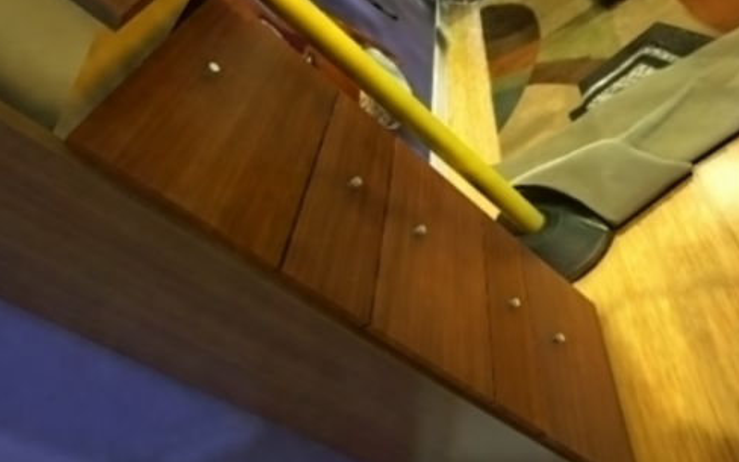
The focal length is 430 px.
**Quick one: the folded rug seen at x=691, y=112 or the wooden drawer seen at x=176, y=137, which is farther out from the camera?**
the folded rug

**Checking: how far is the yellow stanchion post seen at x=550, y=229 from my camera right now?**
about 113.5 centimeters

**Give the 3D distance separating the wooden drawer seen at x=176, y=137 and the folded rug seen at x=691, y=112.**
about 114.8 centimeters

**Need depth of pixel x=202, y=346 from the camera.**
about 60.1 centimeters

